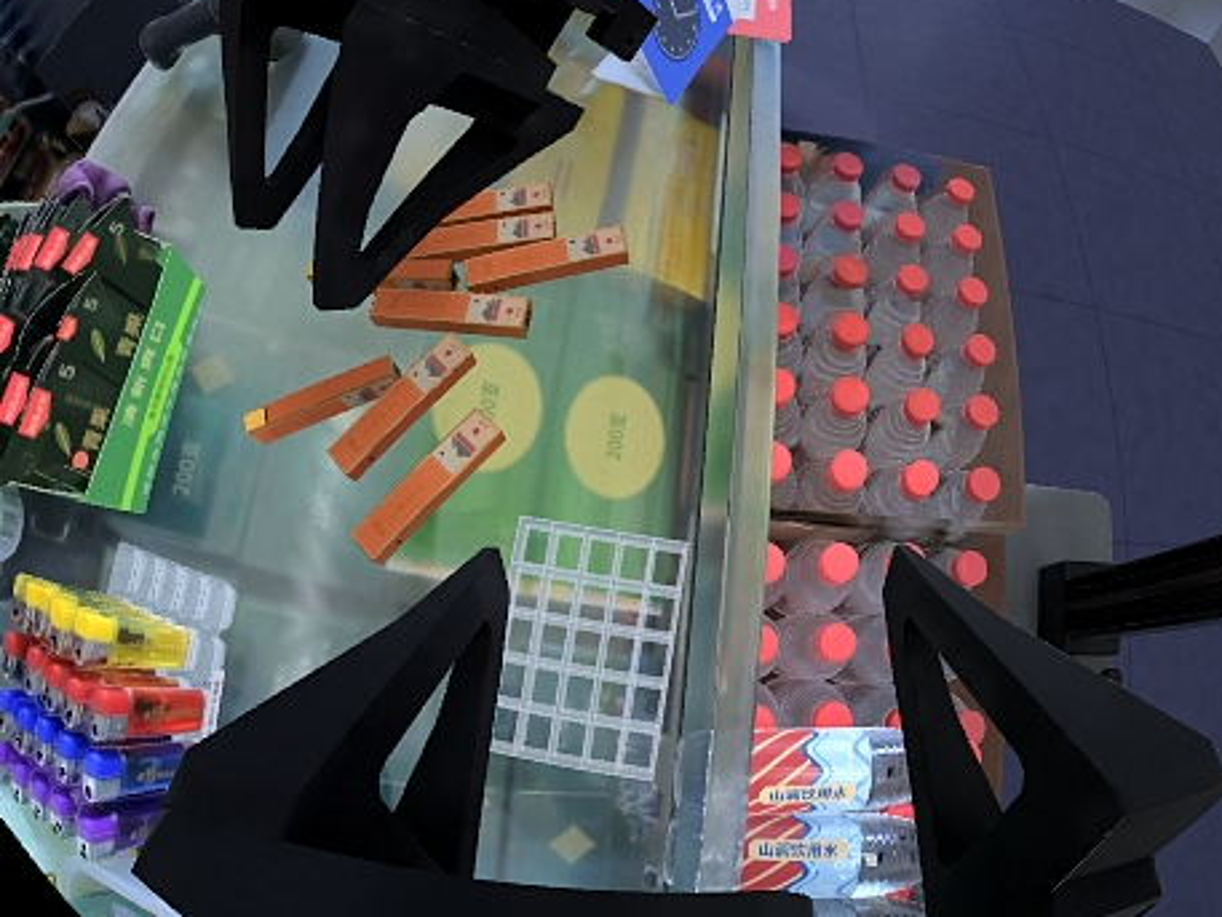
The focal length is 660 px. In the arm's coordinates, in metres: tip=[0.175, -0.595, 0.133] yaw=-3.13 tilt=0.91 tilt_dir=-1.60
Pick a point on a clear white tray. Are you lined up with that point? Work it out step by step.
Clear white tray: at (613, 584)
Going straight down, the gripper lands at: (674, 615)
Error right in the picture: about -0.025 m
Error up in the picture: about 0.012 m
Picture right, in the arm's axes = (cos(yaw), sin(yaw)) = (cos(-3.13), sin(-3.13)) = (-1.000, -0.012)
Picture up, in the arm's axes = (-sin(yaw), cos(yaw)) = (0.012, -1.000)
Move = error right * picture right + error up * picture up = -0.025 * (-1.000, -0.012) + 0.012 * (0.012, -1.000) = (0.025, -0.012) m
Goal = tip + move = (0.175, -0.595) + (0.025, -0.012) = (0.200, -0.607) m
Length of the move = sqrt(0.025^2 + (-0.012)^2) = 0.028 m
Lined up (within 0.02 m)? 0.028 >= 0.02, so no
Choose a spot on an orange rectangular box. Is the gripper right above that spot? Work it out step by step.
Orange rectangular box: at (397, 525)
Going straight down, the gripper lands at: (674, 615)
Error right in the picture: about -0.120 m
Error up in the picture: about 0.033 m
Picture right, in the arm's axes = (cos(yaw), sin(yaw)) = (cos(-3.13), sin(-3.13)) = (-1.000, -0.012)
Picture up, in the arm's axes = (-sin(yaw), cos(yaw)) = (0.012, -1.000)
Move = error right * picture right + error up * picture up = -0.120 * (-1.000, -0.012) + 0.033 * (0.012, -1.000) = (0.120, -0.032) m
Goal = tip + move = (0.175, -0.595) + (0.120, -0.032) = (0.295, -0.627) m
Length of the move = sqrt(0.120^2 + (-0.032)^2) = 0.124 m
Lined up (within 0.02 m)? 0.124 >= 0.02, so no
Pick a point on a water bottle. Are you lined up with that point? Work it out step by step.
Water bottle: at (819, 645)
Going straight down, the gripper lands at: (674, 615)
Error right in the picture: about 0.119 m
Error up in the picture: about -0.011 m
Picture right, in the arm's axes = (cos(yaw), sin(yaw)) = (cos(-3.13), sin(-3.13)) = (-1.000, -0.012)
Picture up, in the arm's axes = (-sin(yaw), cos(yaw)) = (0.012, -1.000)
Move = error right * picture right + error up * picture up = 0.119 * (-1.000, -0.012) + (-0.011) * (0.012, -1.000) = (-0.119, 0.010) m
Goal = tip + move = (0.175, -0.595) + (-0.119, 0.010) = (0.056, -0.585) m
Length of the move = sqrt((-0.119)^2 + 0.010^2) = 0.119 m
Lined up (within 0.02 m)? 0.119 >= 0.02, so no
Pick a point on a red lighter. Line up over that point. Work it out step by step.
Red lighter: at (164, 712)
Going straight down, the gripper lands at: (674, 615)
Error right in the picture: about -0.219 m
Error up in the picture: about -0.060 m
Picture right, in the arm's axes = (cos(yaw), sin(yaw)) = (cos(-3.13), sin(-3.13)) = (-1.000, -0.012)
Picture up, in the arm's axes = (-sin(yaw), cos(yaw)) = (0.012, -1.000)
Move = error right * picture right + error up * picture up = -0.219 * (-1.000, -0.012) + (-0.060) * (0.012, -1.000) = (0.218, 0.063) m
Goal = tip + move = (0.175, -0.595) + (0.218, 0.063) = (0.393, -0.532) m
Length of the move = sqrt(0.218^2 + 0.063^2) = 0.227 m
Lined up before the move (within 0.02 m)? 0.227 >= 0.02, so no
